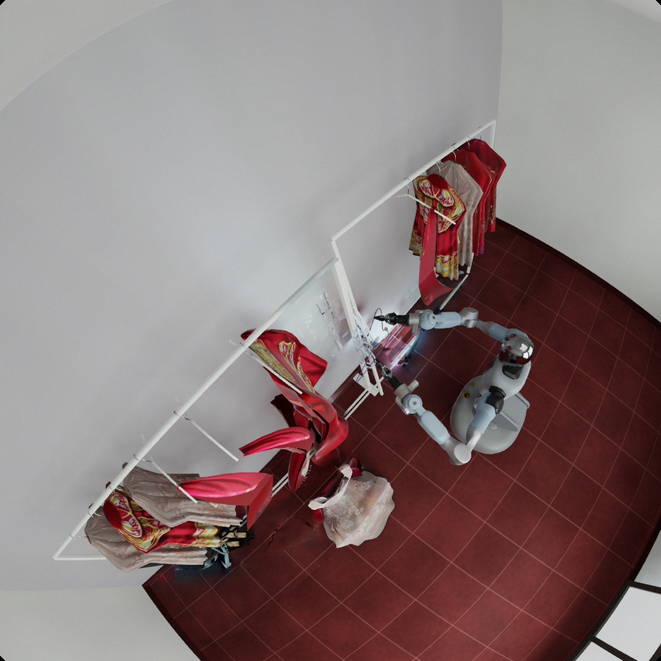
**Question:** Please report the distance between the lens and point (x=354, y=221). (in feet)
**Answer:** 4.2 feet

**Question:** Quick one: the pink floral gown @ (x=361, y=519) nearer the lens than the white clothes rack @ (x=335, y=261)?
**Answer:** No

**Question:** Checking: how far is point (x=392, y=434) from my camera right now? (in feet)
**Answer:** 8.0 feet

**Question:** What's the camera depth reading for the red embroidered garment @ (x=282, y=366)? (in feet)
**Answer:** 4.1 feet

**Question:** Out of point (x=461, y=368) and point (x=235, y=483), which one is the farther away?
**Answer:** Point (x=461, y=368)

**Question:** Point (x=453, y=351) vs point (x=108, y=499): how much deeper into the scene is the first? (in feet)
**Answer:** 5.4 feet

